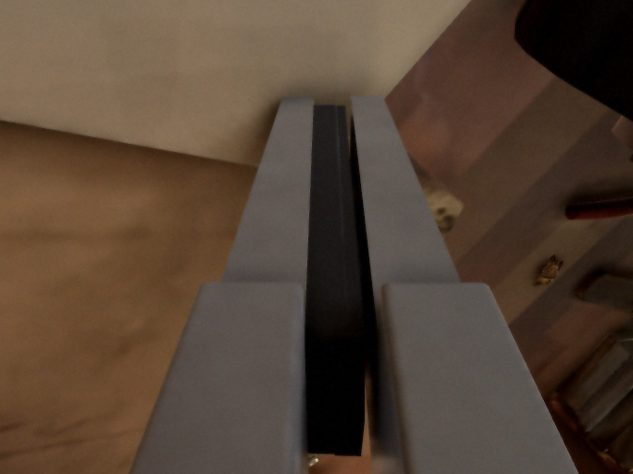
depth from camera for the dark red rod at (587, 208)
(Unit: cm)
39.6
Which way must you shift to be aligned with the dark red rod at (587, 208): left or right?
right
Report fingertip-to-spot at pixel (590, 10) range. (Unit: cm)
14.5
To point the jaws dead-on at the spot at pixel (460, 206), how much should they move horizontally and vertically in the end effector's frame, in cm?
5.0 right / 7.5 down
lateral offset of the spot at pixel (592, 80) from the gripper fingers, in cm?
8.1 right
Looking through the wrist camera, do I go up or down to face the dark red rod at (587, 208) head-on?
down
Teleop check — nudging the hand 20 cm forward, would it still be short of the spot at pixel (460, 206)?
no
How far past the fingertips, in the pointing direction, is the spot at pixel (592, 80), in cm?
11.1
